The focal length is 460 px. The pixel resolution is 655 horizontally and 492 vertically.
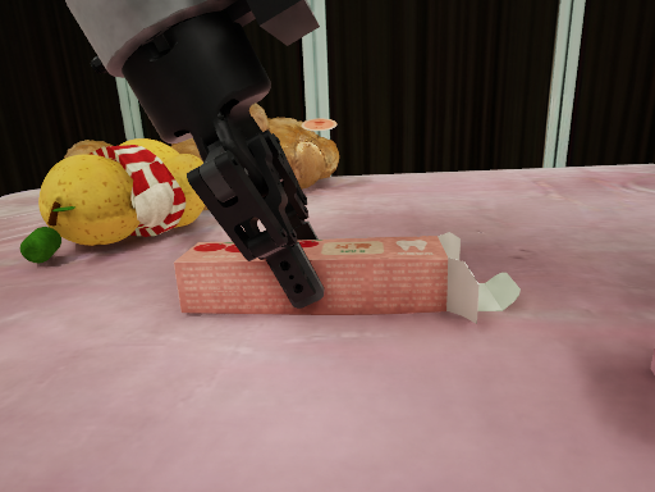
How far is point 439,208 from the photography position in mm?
546

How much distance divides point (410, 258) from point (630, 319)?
0.133m

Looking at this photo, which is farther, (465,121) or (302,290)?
(465,121)

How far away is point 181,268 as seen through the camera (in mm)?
292

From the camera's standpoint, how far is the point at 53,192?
41.4cm

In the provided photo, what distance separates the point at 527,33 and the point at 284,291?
3.308 ft

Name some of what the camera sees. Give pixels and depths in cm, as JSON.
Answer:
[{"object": "yellow plush toy", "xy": [137, 200], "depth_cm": 41.0}, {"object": "toothpaste box", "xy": [351, 268], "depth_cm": 28.5}]

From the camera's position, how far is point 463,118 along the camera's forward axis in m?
1.110

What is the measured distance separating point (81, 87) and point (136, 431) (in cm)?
119.0

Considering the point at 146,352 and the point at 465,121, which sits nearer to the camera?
the point at 146,352

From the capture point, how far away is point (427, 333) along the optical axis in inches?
10.48

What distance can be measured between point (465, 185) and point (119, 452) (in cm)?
58.5

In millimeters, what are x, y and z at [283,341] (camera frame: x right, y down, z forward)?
(-25, 55, 265)

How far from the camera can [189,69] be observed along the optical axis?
0.799ft

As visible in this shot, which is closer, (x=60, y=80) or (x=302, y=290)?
(x=302, y=290)

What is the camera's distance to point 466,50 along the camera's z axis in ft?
3.488

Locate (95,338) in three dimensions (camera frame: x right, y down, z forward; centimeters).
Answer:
(-14.0, 5.6, 27.8)

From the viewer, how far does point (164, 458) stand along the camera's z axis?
7.19 inches
